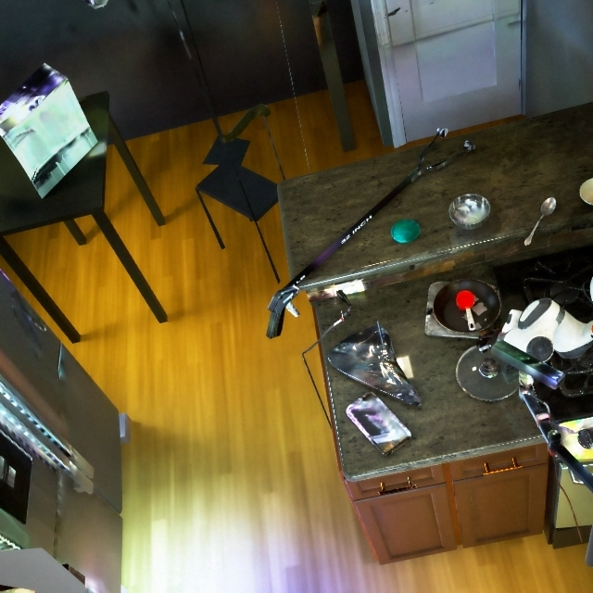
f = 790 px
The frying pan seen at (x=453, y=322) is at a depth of 2.40 metres.
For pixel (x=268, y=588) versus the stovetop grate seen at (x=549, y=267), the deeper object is pixel (x=268, y=588).
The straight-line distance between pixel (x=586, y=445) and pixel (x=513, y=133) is 1.04 metres.
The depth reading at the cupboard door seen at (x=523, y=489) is 2.45 metres.
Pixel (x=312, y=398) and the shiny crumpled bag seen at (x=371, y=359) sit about 1.10 metres from each other.
